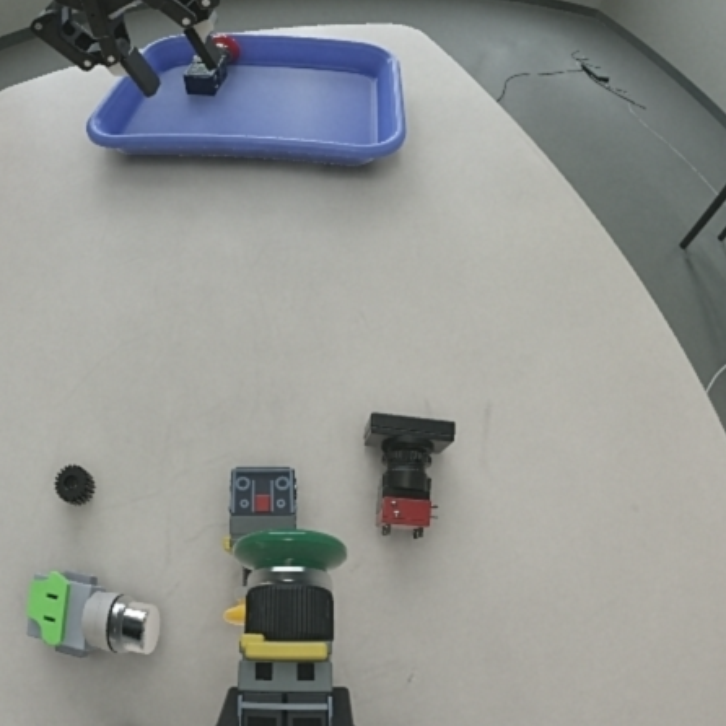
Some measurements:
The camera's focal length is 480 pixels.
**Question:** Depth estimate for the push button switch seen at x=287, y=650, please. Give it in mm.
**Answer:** 117 millimeters

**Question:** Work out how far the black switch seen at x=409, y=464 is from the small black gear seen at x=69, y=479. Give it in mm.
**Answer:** 187 millimeters

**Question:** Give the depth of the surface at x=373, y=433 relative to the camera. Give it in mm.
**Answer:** 249 millimeters

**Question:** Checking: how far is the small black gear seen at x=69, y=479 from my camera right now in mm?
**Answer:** 228 millimeters

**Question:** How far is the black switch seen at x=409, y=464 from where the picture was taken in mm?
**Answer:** 246 millimeters

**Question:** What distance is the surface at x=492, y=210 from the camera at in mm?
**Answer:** 389 millimeters

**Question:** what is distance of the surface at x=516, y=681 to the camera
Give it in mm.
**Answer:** 219 millimeters

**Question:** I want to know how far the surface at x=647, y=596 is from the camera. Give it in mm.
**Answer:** 249 millimeters

